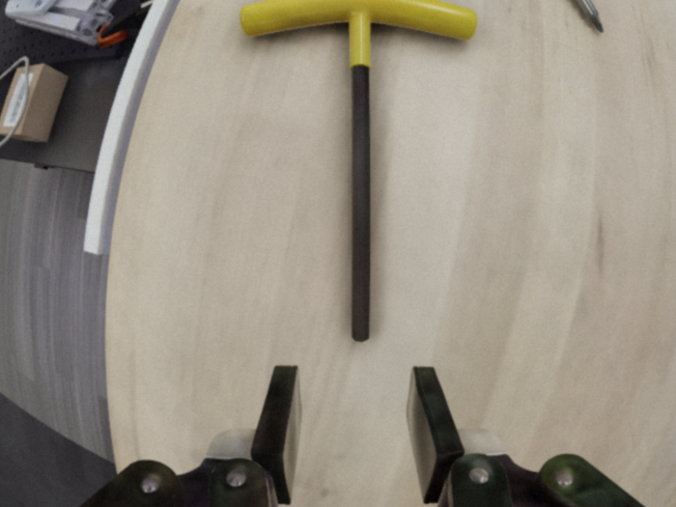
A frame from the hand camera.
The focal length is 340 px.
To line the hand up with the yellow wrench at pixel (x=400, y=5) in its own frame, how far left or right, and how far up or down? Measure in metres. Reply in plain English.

The sideways and vertical offset from the gripper's axis to the yellow wrench at pixel (x=400, y=5) is 0.026 meters right and 0.153 meters up.

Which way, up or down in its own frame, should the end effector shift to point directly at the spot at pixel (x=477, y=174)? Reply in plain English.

For pointing at the spot at pixel (x=477, y=174), the required vertical shift in the end effector's frame is up.

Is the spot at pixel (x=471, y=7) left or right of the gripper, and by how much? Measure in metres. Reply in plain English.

The left/right displacement of the spot at pixel (x=471, y=7) relative to the tool tip is 0.074 meters right.

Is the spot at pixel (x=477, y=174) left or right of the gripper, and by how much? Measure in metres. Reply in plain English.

The left/right displacement of the spot at pixel (x=477, y=174) relative to the tool tip is 0.066 meters right.

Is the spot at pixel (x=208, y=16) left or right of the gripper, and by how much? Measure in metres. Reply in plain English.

The left/right displacement of the spot at pixel (x=208, y=16) relative to the tool tip is 0.087 meters left.

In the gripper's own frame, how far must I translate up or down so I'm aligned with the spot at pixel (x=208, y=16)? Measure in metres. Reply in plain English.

The up/down move of the end effector in its own frame that lines it up with the spot at pixel (x=208, y=16) is 0.164 meters up.

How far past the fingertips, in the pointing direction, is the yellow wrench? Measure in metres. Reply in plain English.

Projected onto the approach axis, the distance from the fingertips to the yellow wrench comes to 0.090 meters.

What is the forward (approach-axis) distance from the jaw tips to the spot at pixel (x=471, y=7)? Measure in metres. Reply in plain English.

The forward distance from the fingertips along the tool axis to the spot at pixel (x=471, y=7) is 0.113 meters.

